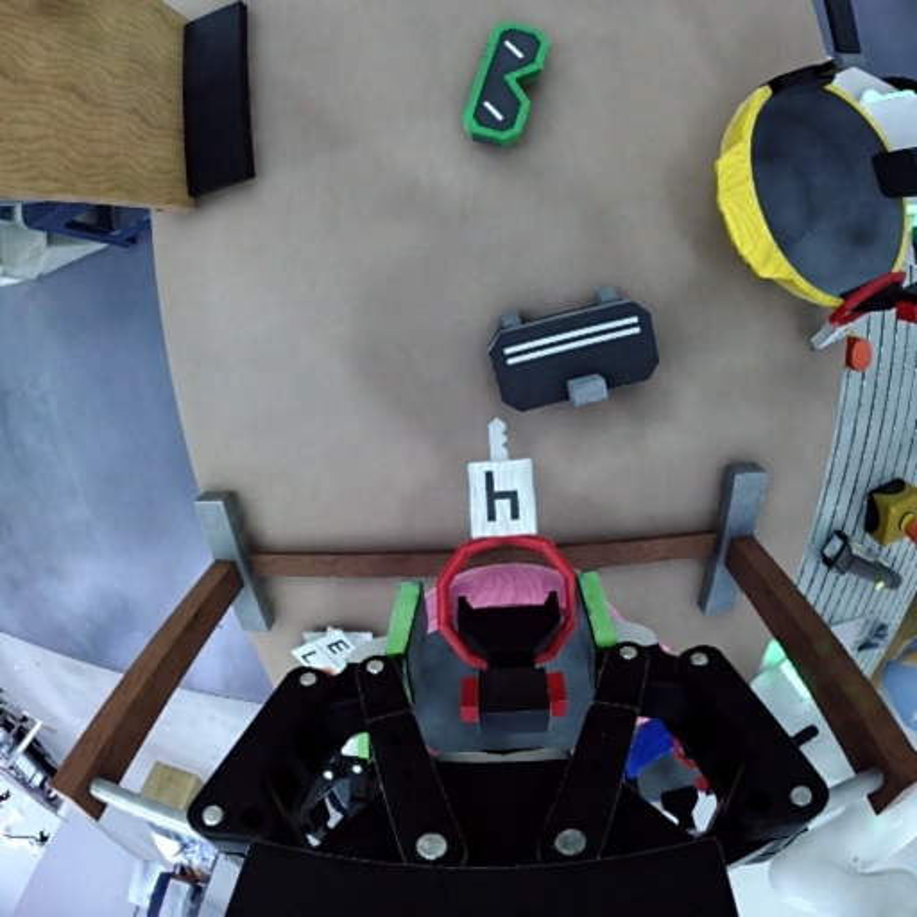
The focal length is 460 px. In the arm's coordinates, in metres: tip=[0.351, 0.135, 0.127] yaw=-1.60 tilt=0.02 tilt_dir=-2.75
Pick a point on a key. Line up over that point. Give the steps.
Key: pixel (502, 495)
Where the gripper would land: (496, 510)
Gap right in the picture ≈ 0.004 m
Gap up in the picture ≈ 0.005 m
Picture right, in the arm's axes = (cos(yaw), sin(yaw)) = (cos(-1.60), sin(-1.60)) = (-0.029, -1.000)
Picture up, in the arm's axes = (-sin(yaw), cos(yaw)) = (1.000, -0.029)
Move = gap right * picture right + gap up * picture up = 0.004 * (-0.029, -1.000) + 0.005 * (1.000, -0.029) = (0.005, -0.004) m
Goal = tip + move = (0.351, 0.135) + (0.005, -0.004) = (0.356, 0.131) m
Distance to move = sqrt(0.005^2 + (-0.004)^2) = 0.006 m
Lined up before the move (within 0.02 m)? 0.006 < 0.02, so yes
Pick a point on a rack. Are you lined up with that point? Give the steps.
Rack: pixel (794, 622)
Where the gripper would land: (496, 510)
Gap right in the picture ≈ 0.199 m
Gap up in the picture ≈ -0.107 m
Picture right, in the arm's axes = (cos(yaw), sin(yaw)) = (cos(-1.60), sin(-1.60)) = (-0.029, -1.000)
Picture up, in the arm's axes = (-sin(yaw), cos(yaw)) = (1.000, -0.029)
Move = gap right * picture right + gap up * picture up = 0.199 * (-0.029, -1.000) + (-0.107) * (1.000, -0.029) = (-0.113, -0.196) m
Goal = tip + move = (0.351, 0.135) + (-0.113, -0.196) = (0.238, -0.061) m
Distance to move = sqrt((-0.113)^2 + (-0.196)^2) = 0.226 m
Lined up (within 0.02 m)? 0.226 >= 0.02, so no
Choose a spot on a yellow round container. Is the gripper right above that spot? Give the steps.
Yellow round container: pixel (837, 190)
Where the gripper would land: (496, 510)
Gap right in the picture ≈ 0.292 m
Gap up in the picture ≈ 0.185 m
Picture right, in the arm's axes = (cos(yaw), sin(yaw)) = (cos(-1.60), sin(-1.60)) = (-0.029, -1.000)
Picture up, in the arm's axes = (-sin(yaw), cos(yaw)) = (1.000, -0.029)
Move = gap right * picture right + gap up * picture up = 0.292 * (-0.029, -1.000) + 0.185 * (1.000, -0.029) = (0.177, -0.297) m
Goal = tip + move = (0.351, 0.135) + (0.177, -0.297) = (0.528, -0.162) m
Distance to move = sqrt(0.177^2 + (-0.297)^2) = 0.346 m
Lined up (within 0.02 m)? 0.346 >= 0.02, so no
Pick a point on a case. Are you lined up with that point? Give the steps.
Case: pixel (624, 328)
Where the gripper would land: (496, 510)
Gap right in the picture ≈ 0.092 m
Gap up in the picture ≈ 0.072 m
Picture right, in the arm's axes = (cos(yaw), sin(yaw)) = (cos(-1.60), sin(-1.60)) = (-0.029, -1.000)
Picture up, in the arm's axes = (-sin(yaw), cos(yaw)) = (1.000, -0.029)
Move = gap right * picture right + gap up * picture up = 0.092 * (-0.029, -1.000) + 0.072 * (1.000, -0.029) = (0.069, -0.094) m
Goal = tip + move = (0.351, 0.135) + (0.069, -0.094) = (0.420, 0.041) m
Distance to move = sqrt(0.069^2 + (-0.094)^2) = 0.117 m
Lined up (within 0.02 m)? 0.117 >= 0.02, so no
